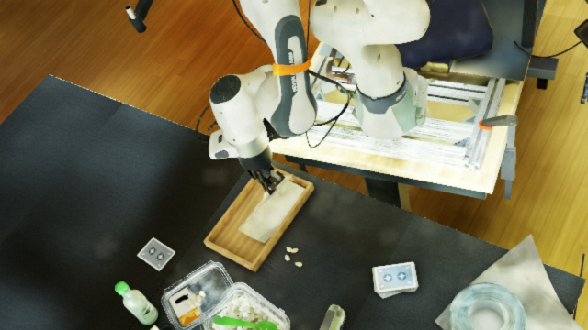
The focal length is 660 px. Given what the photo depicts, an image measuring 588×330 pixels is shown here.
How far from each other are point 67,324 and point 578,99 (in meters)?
2.040

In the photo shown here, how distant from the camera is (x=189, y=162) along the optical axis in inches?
73.62

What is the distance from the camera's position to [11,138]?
2095mm

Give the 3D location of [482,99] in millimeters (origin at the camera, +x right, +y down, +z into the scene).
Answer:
(475, -165, 1666)

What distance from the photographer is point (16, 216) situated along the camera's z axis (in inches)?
74.66

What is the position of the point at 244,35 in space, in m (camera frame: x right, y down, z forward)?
(-0.242, -0.641, 3.270)

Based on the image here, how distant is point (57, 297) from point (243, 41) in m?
1.845

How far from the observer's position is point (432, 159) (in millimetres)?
1611

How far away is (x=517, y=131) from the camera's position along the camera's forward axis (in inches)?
101.48

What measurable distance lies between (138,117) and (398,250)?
3.028 ft

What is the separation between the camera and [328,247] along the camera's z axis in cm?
161.1

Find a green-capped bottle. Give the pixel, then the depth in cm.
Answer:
[139, 306], 152.3 cm

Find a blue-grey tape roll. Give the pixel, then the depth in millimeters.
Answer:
(498,292), 1401 millimeters

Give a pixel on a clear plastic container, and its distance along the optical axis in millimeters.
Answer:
[262,302], 1498 millimeters

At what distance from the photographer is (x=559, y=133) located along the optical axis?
2530 mm

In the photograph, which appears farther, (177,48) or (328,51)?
(177,48)

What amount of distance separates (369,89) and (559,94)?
56.08 inches

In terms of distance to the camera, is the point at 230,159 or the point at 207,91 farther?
the point at 207,91

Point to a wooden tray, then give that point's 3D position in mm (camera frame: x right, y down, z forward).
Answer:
(299, 200), at (13, 90, 1680)

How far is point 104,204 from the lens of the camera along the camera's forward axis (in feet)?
6.066
